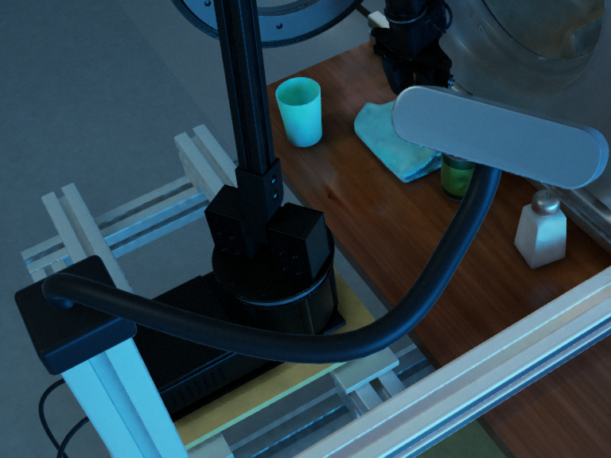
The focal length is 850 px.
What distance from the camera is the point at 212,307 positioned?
0.695 m

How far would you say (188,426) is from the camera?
2.208ft

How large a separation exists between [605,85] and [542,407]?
0.275 m

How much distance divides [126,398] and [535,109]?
52.0cm

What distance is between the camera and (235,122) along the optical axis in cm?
58.9

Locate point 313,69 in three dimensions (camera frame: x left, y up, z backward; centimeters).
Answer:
(-1.0, 19.6, -104.1)

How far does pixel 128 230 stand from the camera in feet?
3.054

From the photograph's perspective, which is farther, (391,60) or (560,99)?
(391,60)

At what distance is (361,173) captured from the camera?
913mm

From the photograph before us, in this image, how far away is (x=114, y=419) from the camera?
45.1 centimetres

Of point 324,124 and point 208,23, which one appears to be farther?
point 324,124

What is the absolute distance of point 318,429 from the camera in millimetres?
739

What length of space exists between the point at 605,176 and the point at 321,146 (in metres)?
0.315

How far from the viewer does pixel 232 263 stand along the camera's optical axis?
679 millimetres

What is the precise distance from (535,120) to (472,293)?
18.40 inches

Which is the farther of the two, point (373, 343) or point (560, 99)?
point (560, 99)

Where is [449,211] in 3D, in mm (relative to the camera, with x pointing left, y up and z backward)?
(-147, 17, -862)
